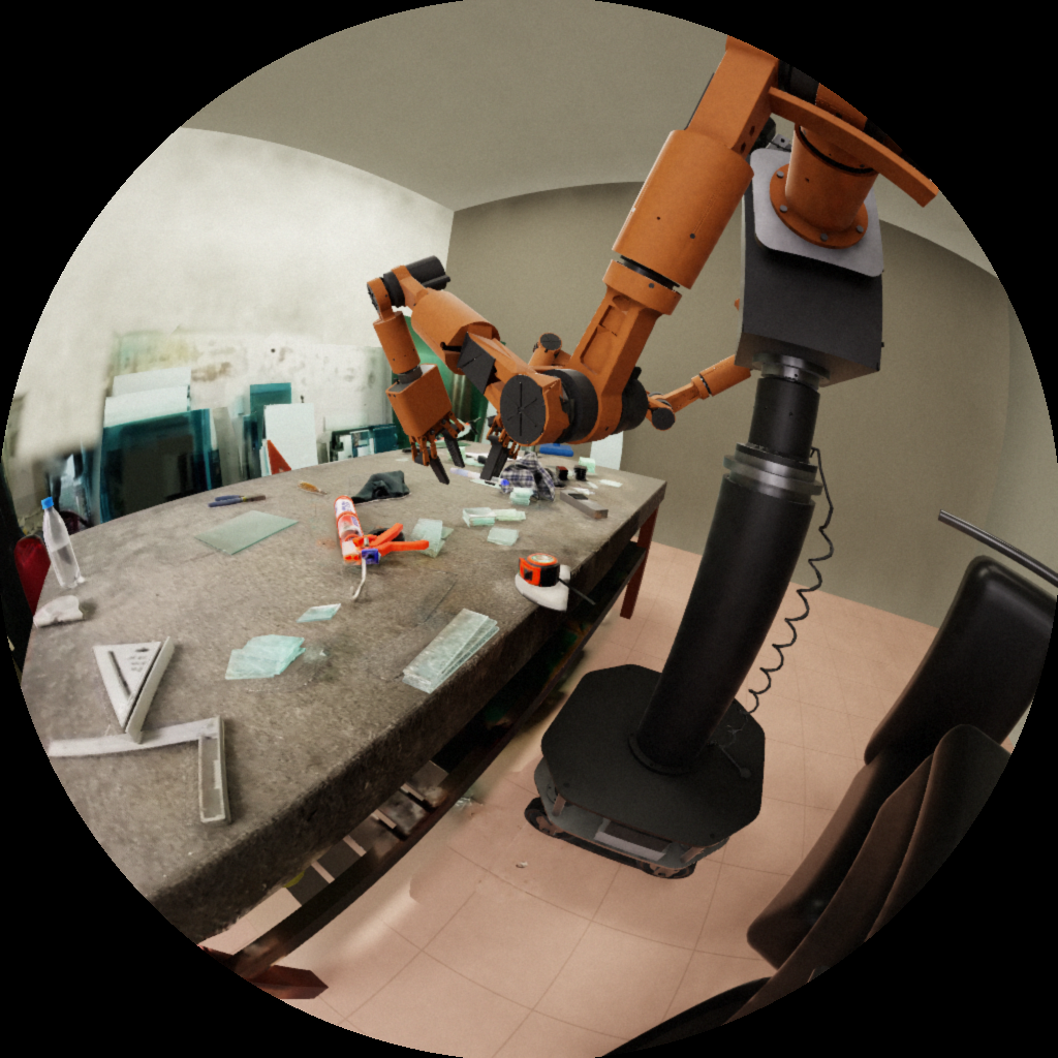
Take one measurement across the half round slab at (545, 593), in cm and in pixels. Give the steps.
Physical span ≈ 9.3 cm
Edge pixels: (515, 587), (569, 598)
Apparent span = √((569 - 515)² + (598 - 587)²) = 55 px
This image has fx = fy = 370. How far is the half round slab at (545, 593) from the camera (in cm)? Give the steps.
Distance = focal length × physical span / apparent span = 370 × 9.3 / 55 = 62.6 cm
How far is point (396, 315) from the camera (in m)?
0.405
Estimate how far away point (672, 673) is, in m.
0.586
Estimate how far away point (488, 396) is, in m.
0.299
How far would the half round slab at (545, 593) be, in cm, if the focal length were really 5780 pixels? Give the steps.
Distance = focal length × physical span / apparent span = 5780 × 9.3 / 55 = 977.3 cm
